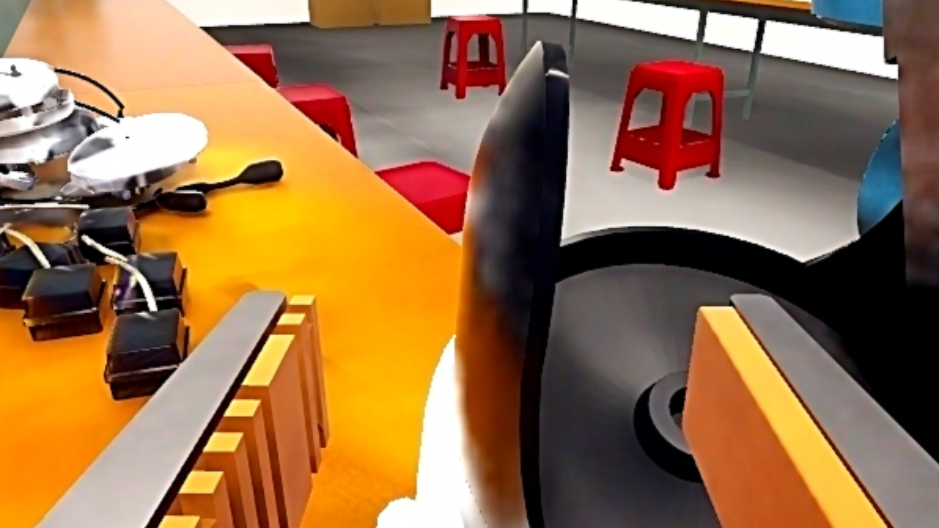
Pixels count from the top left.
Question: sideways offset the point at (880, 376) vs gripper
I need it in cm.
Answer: right: 8.1

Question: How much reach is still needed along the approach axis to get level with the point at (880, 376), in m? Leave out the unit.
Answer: 0.071

